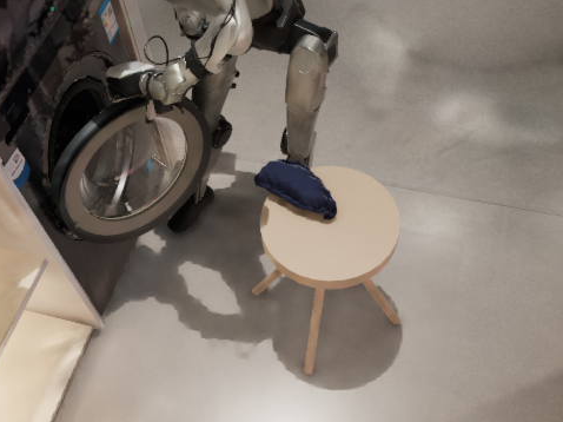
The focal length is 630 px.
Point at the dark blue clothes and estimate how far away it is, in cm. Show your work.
Pixel: (289, 182)
Edges: (264, 166), (336, 205)
Apparent size = sqrt((336 - 264)**2 + (205 - 166)**2) = 82 px
True size ~ 20.5 cm
Distance from the camera = focal length * true size / apparent size = 630 * 20.5 / 82 = 157.5 cm
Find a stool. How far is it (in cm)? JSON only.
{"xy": [359, 217], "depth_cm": 152.3}
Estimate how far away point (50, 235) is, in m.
1.565
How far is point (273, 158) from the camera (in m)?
2.225
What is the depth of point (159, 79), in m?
1.254
